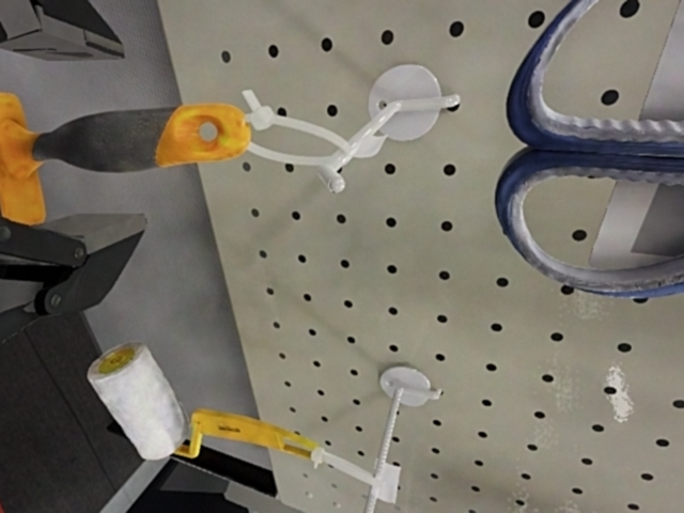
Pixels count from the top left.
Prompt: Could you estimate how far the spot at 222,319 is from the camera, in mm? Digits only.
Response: 362

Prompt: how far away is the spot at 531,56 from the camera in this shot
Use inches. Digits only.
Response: 3.2

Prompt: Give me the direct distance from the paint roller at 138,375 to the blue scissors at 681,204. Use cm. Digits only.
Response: 27.0

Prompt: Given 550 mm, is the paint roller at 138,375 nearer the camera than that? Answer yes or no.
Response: yes

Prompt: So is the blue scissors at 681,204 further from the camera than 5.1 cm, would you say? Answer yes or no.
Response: yes

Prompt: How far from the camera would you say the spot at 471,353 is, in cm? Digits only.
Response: 22.8

